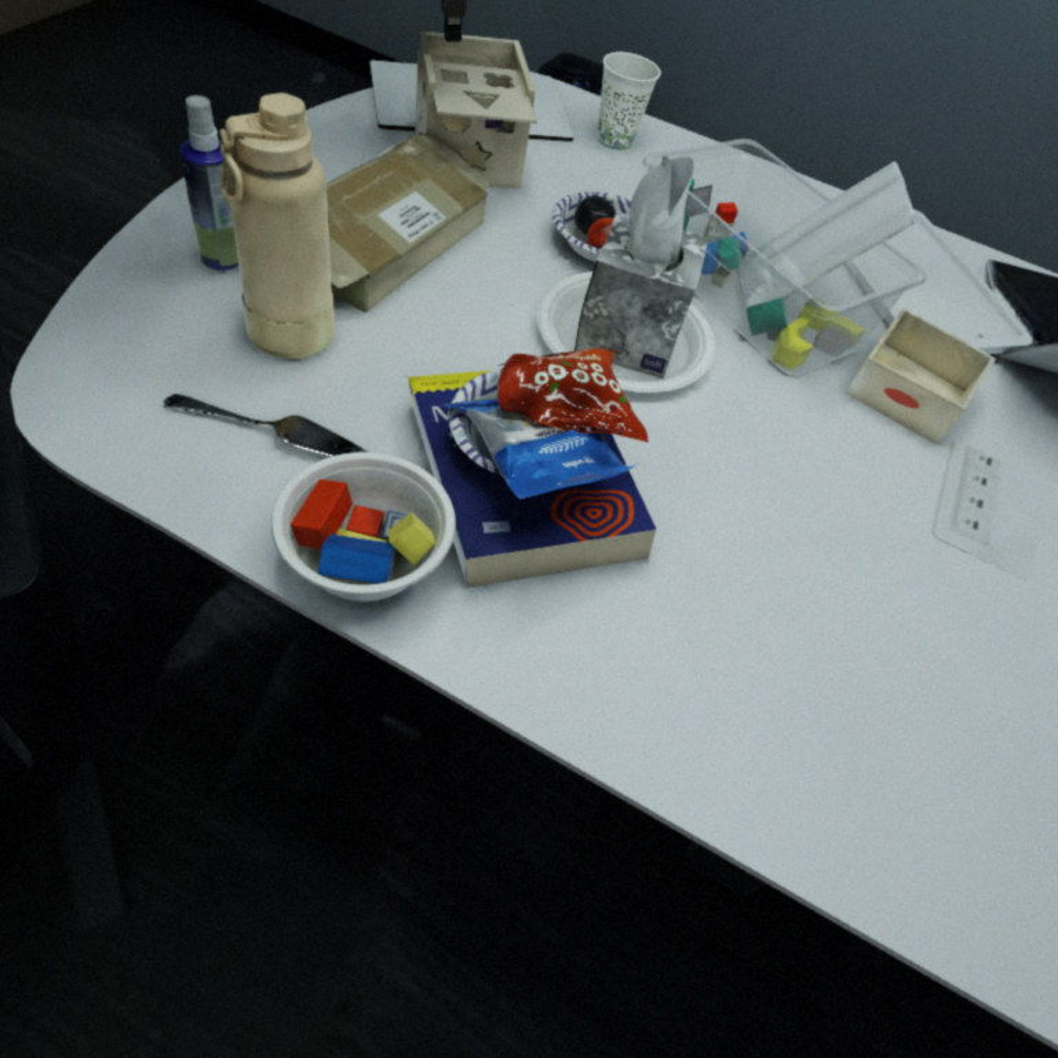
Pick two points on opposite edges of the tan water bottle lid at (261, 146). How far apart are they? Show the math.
Real span ~ 5.8 cm
Edges: (244, 114), (276, 172)
Apparent span = sqrt((276 - 244)**2 + (172 - 114)**2) = 66 px
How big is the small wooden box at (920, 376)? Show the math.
Real span ~ 12.8 cm
Edges: (873, 349), (968, 403)
Apparent span = sqrt((968 - 873)**2 + (403 - 349)**2) = 109 px
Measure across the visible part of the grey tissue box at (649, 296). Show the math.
Real span ~ 11.3 cm
Edges: (591, 277), (687, 309)
Apparent span = sqrt((687 - 591)**2 + (309 - 277)**2) = 101 px
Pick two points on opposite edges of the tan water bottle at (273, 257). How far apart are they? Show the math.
Real span ~ 8.8 cm
Edges: (238, 259), (329, 254)
Apparent span = sqrt((329 - 238)**2 + (259 - 254)**2) = 91 px
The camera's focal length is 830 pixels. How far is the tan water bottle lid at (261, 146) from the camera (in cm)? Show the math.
Distance from the camera = focal length * real span / apparent span = 830 * 5.8 / 66 = 72.9 cm
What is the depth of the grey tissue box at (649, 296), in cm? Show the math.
Distance from the camera = focal length * real span / apparent span = 830 * 11.3 / 101 = 92.9 cm
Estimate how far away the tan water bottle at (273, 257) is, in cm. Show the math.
Distance from the camera = focal length * real span / apparent span = 830 * 8.8 / 91 = 80.3 cm
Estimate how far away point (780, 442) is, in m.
0.975
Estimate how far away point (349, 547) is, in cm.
70.7
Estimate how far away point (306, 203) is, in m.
0.781
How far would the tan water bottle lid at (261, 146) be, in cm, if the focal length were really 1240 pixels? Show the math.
Distance from the camera = focal length * real span / apparent span = 1240 * 5.8 / 66 = 109.0 cm
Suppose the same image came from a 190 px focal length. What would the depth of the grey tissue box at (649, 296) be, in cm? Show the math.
Distance from the camera = focal length * real span / apparent span = 190 * 11.3 / 101 = 21.3 cm
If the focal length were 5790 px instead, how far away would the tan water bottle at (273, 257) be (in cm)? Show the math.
Distance from the camera = focal length * real span / apparent span = 5790 * 8.8 / 91 = 559.9 cm
